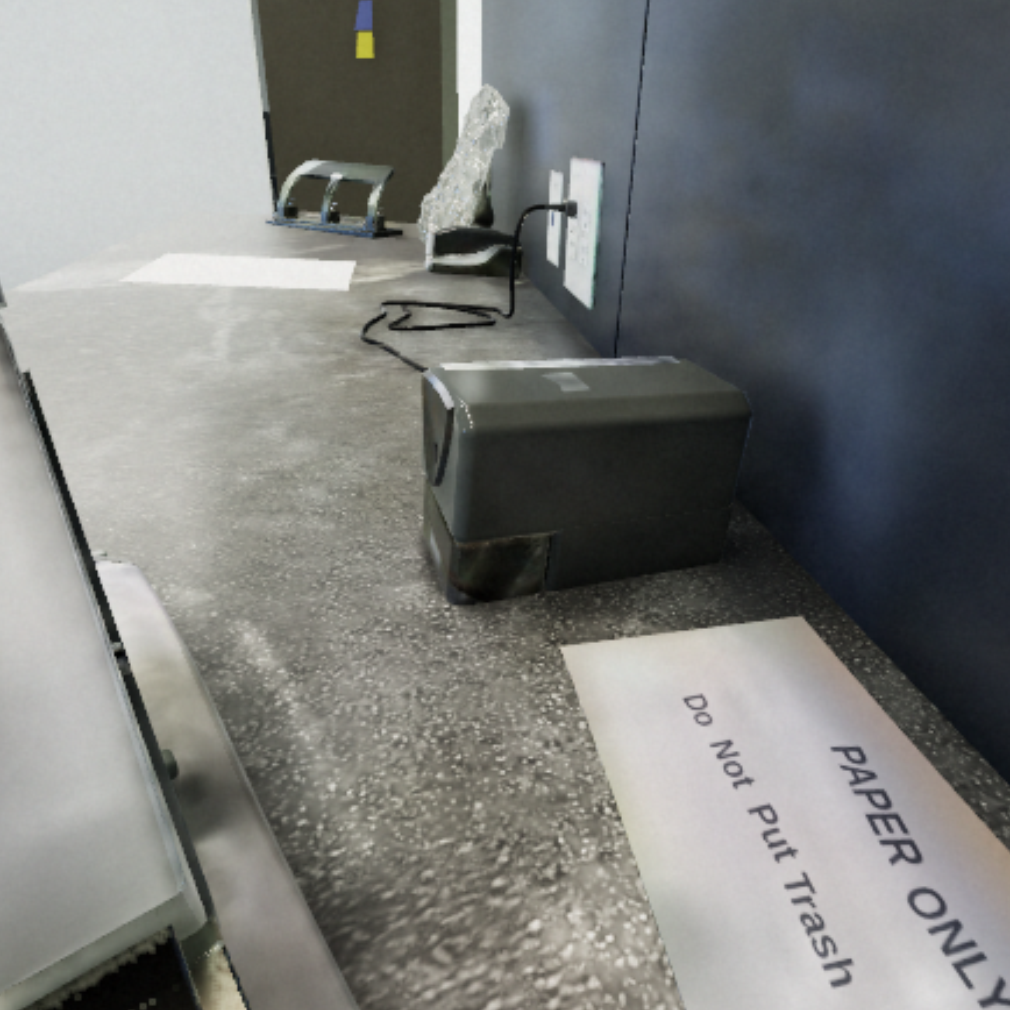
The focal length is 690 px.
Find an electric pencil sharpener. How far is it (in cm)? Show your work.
Location: (624, 480)
Opposite edges: (424, 485), (739, 476)
Apparent span = √((739 - 424)² + (485 - 476)²) = 315 px
True span ≈ 15.7 cm
Distance = focal length × true span / apparent span = 690 × 15.7 / 315 = 34.4 cm
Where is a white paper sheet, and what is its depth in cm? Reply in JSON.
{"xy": [245, 273], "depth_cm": 95.9}
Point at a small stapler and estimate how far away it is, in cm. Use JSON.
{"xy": [482, 254], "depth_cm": 108.8}
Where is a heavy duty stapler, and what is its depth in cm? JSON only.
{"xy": [3, 878], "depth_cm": 9.8}
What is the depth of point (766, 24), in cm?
39.7
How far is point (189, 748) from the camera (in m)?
0.215
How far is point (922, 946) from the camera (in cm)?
19.9
